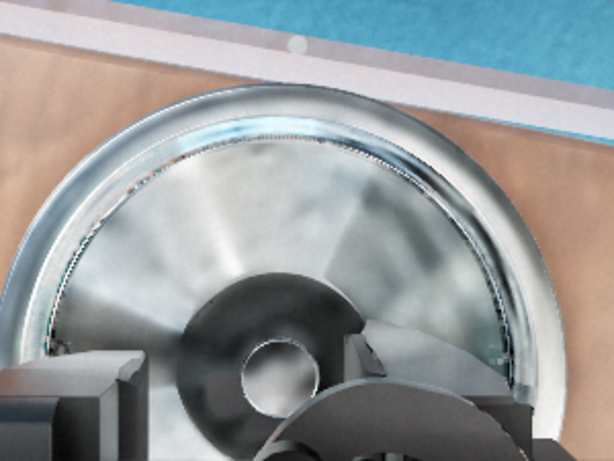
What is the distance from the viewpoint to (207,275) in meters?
0.187

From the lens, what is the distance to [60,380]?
12.9 cm

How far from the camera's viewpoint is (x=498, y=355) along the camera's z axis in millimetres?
194

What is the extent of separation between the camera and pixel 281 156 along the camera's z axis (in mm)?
189

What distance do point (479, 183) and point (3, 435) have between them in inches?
3.96

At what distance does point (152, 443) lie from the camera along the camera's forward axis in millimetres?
189

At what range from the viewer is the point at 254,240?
188 mm

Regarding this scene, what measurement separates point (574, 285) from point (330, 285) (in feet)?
0.142

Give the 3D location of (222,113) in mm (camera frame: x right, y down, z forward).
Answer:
(-15, -20, 185)

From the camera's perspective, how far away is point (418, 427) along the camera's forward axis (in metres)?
0.113

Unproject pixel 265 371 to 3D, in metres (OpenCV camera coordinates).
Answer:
(-0.007, 0.023, 0.183)

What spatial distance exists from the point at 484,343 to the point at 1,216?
8.7 centimetres

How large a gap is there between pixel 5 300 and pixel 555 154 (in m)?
0.099

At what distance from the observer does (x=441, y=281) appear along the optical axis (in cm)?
19.2

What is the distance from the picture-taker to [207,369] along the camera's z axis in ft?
0.617

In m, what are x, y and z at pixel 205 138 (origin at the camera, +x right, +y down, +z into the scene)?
(-0.018, -0.016, 0.187)
